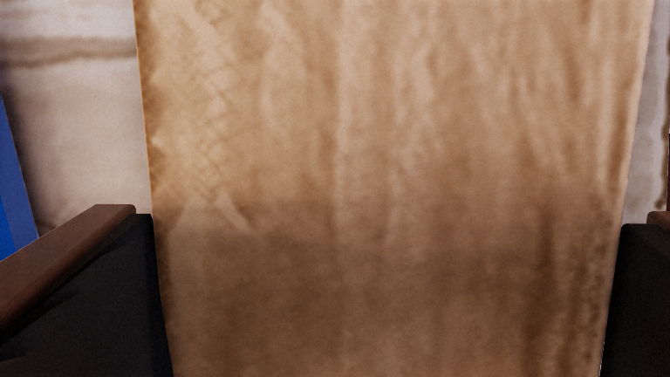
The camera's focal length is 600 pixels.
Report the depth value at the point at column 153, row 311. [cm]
Close to 6.1 cm.
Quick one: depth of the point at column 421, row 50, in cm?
It's 5.3 cm away.
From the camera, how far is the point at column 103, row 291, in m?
It's about 0.049 m away.
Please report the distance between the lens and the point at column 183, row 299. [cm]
6.2 cm, roughly.
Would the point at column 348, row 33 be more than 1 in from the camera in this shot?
yes
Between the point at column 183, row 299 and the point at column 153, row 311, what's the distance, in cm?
I'd say 0.3 cm.
